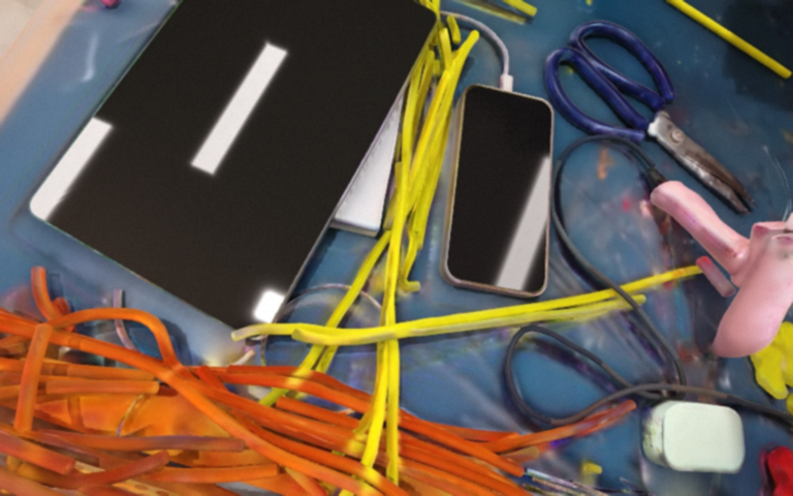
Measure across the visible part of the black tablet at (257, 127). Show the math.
True span ≈ 16.1 cm
Opposite edges: (135, 59), (354, 182)
Span in the image = √((354 - 135)² + (182 - 59)²) = 251 px
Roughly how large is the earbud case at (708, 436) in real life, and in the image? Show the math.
True span ≈ 6.5 cm
Opposite edges: (642, 433), (744, 439)
Span in the image = √((744 - 642)² + (439 - 433)²) = 102 px
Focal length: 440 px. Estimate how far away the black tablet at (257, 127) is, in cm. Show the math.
Depth = focal length × true span / span in the image = 440 × 16.1 / 251 = 28.2 cm
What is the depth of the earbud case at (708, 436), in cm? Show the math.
Depth = focal length × true span / span in the image = 440 × 6.5 / 102 = 28.0 cm
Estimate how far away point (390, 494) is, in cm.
20.9
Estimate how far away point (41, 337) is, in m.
0.204
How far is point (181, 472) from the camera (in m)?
0.209
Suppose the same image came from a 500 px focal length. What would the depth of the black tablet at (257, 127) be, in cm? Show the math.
Depth = focal length × true span / span in the image = 500 × 16.1 / 251 = 32.1 cm
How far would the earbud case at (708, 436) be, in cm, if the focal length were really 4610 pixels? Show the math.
Depth = focal length × true span / span in the image = 4610 × 6.5 / 102 = 293.8 cm
